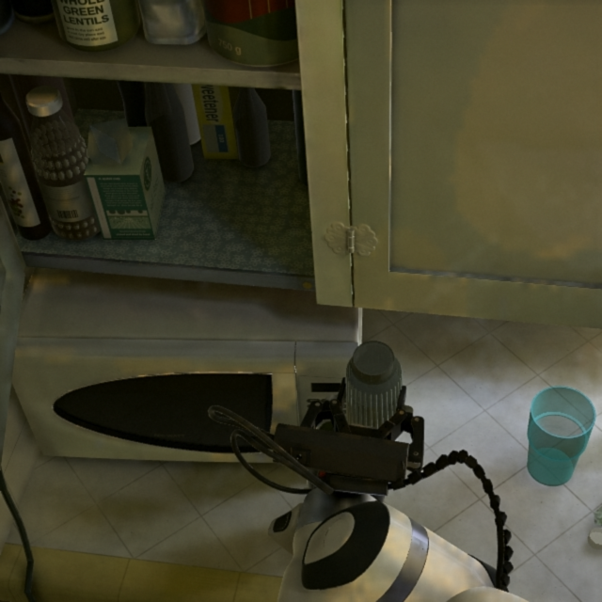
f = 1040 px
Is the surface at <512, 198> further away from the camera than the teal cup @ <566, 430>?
no
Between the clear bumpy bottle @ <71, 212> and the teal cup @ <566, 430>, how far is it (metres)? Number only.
0.74
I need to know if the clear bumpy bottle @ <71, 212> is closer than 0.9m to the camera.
no
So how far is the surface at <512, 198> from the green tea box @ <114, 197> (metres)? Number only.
0.48
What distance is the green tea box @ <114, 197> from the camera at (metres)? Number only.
1.27
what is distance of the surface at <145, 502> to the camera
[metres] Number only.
1.48
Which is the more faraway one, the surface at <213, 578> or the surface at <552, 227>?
surface at <213, 578>
